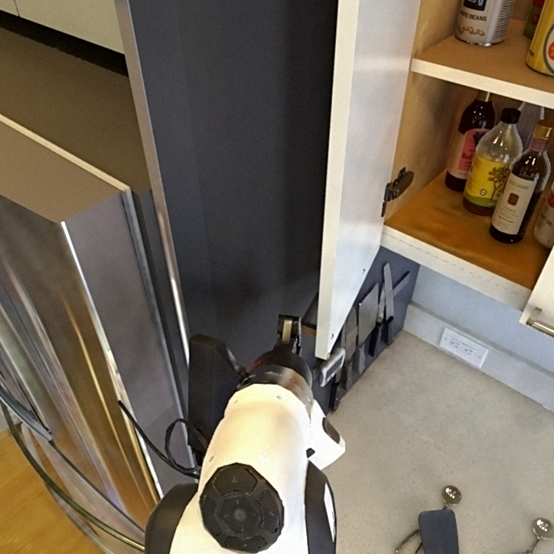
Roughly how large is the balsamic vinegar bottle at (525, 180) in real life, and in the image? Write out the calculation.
Physical span: about 22.0 cm
Edge pixels: (501, 242), (549, 120)
Span in pixels = sqrt((549 - 501)^2 + (242 - 120)^2) = 131 px
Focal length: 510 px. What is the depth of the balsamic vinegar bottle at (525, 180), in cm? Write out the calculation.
Depth = focal length * physical span / span in pixels = 510 * 22.0 / 131 = 85.6 cm
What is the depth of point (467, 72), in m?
0.717
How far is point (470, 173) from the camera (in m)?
0.956
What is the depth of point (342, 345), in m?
1.117
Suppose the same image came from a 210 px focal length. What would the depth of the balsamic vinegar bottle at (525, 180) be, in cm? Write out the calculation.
Depth = focal length * physical span / span in pixels = 210 * 22.0 / 131 = 35.3 cm
